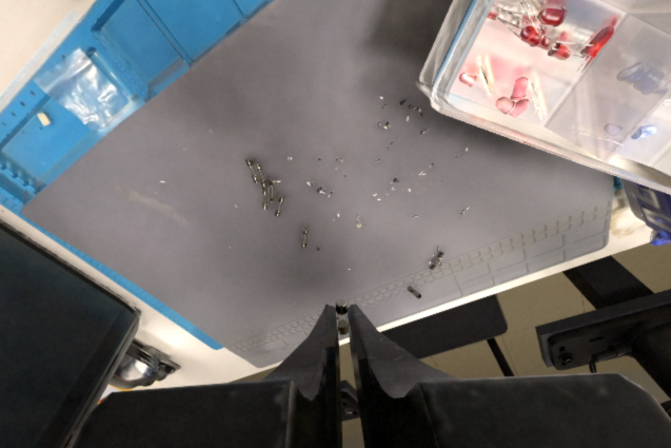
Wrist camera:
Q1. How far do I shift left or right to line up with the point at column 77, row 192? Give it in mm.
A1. About 193 millimeters to the left.

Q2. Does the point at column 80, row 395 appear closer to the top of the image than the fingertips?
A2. No.

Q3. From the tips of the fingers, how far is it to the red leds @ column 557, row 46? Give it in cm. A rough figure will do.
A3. 13 centimeters in a straight line.

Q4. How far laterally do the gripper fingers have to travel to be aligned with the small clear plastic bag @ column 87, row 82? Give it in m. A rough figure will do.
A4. Just about 0.15 meters to the left.

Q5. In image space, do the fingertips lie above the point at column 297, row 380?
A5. Yes.

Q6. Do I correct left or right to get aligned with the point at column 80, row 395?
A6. My answer: left.

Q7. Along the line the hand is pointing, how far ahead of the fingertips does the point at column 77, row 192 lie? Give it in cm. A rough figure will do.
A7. 12 centimeters forward.

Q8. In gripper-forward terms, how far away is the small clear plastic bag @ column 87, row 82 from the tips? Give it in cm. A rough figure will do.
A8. The small clear plastic bag @ column 87, row 82 is 13 centimeters ahead.

